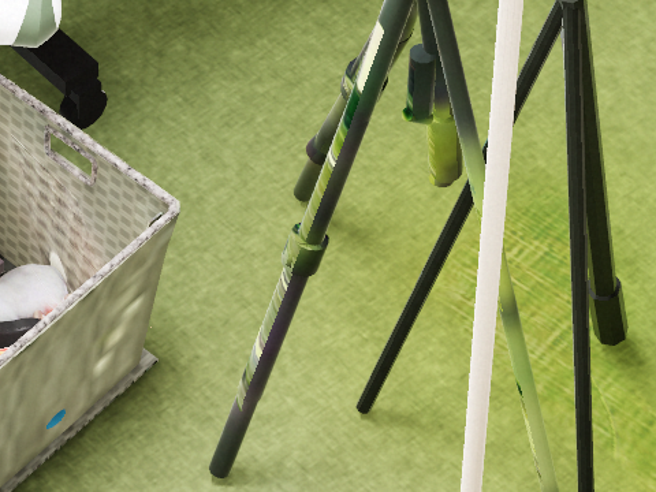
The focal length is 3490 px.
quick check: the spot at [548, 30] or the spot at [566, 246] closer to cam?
the spot at [548, 30]
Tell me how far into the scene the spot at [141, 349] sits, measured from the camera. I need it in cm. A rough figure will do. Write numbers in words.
four hundred seventy-three centimetres
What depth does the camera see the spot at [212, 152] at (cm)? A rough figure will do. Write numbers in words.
five hundred two centimetres
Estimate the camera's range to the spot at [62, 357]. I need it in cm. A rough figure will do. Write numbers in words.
four hundred fifty-two centimetres
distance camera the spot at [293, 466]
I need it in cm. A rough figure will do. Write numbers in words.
four hundred sixty-six centimetres
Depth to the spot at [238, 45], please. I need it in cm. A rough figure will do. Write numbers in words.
five hundred sixteen centimetres
